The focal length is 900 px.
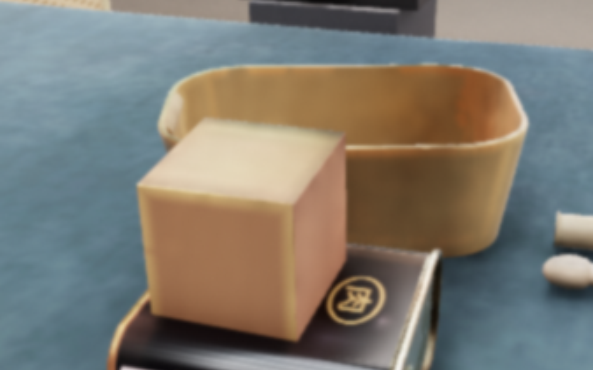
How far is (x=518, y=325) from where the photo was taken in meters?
0.360

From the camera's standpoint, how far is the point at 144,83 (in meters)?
0.639

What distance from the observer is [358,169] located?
0.385 meters

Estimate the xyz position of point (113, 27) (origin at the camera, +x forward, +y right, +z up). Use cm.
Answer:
(77.1, -15.5, 13.2)

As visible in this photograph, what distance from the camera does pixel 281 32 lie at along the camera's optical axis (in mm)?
740

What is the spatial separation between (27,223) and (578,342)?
0.877 feet

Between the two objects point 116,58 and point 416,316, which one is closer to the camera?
point 416,316

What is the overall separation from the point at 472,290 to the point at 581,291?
0.045 m

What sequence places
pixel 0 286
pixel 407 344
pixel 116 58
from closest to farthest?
1. pixel 407 344
2. pixel 0 286
3. pixel 116 58

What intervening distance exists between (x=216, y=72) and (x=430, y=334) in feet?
0.665

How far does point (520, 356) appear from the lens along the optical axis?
0.341 metres

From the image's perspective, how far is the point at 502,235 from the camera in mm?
427

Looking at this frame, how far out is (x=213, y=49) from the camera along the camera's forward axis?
704 millimetres

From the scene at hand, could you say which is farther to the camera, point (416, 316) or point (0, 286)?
point (0, 286)

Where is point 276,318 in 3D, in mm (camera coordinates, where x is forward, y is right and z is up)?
(271, -6, -40)

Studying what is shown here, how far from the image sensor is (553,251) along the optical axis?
413 mm

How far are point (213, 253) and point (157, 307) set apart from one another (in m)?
0.032
